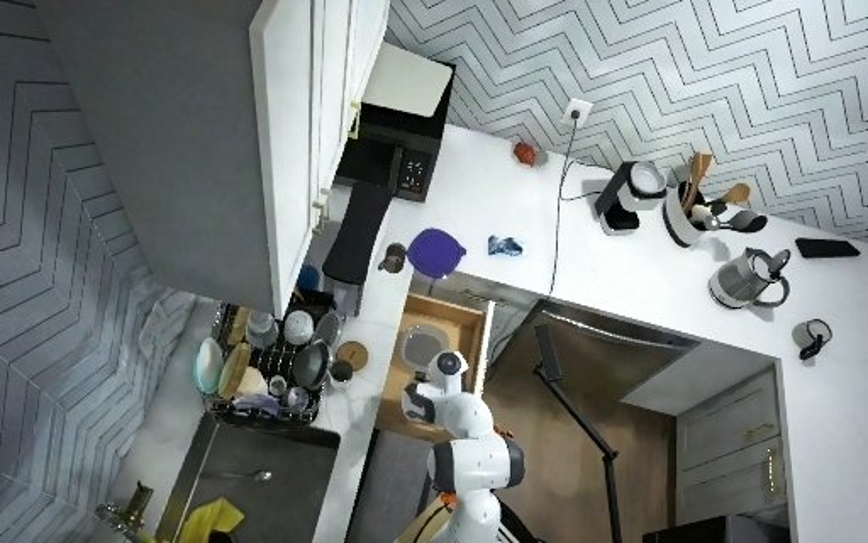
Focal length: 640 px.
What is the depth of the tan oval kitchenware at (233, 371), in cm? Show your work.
Physical size ≈ 15.6 cm
Edges: (224, 398), (243, 343)
Apparent size = √((243 − 224)² + (398 − 343)²) = 58 px
Depth = focal length × physical size ÷ apparent size = 640 × 15.6 ÷ 58 = 172.1 cm
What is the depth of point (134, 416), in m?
1.717
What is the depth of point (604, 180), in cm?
251.9
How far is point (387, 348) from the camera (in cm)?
202.3
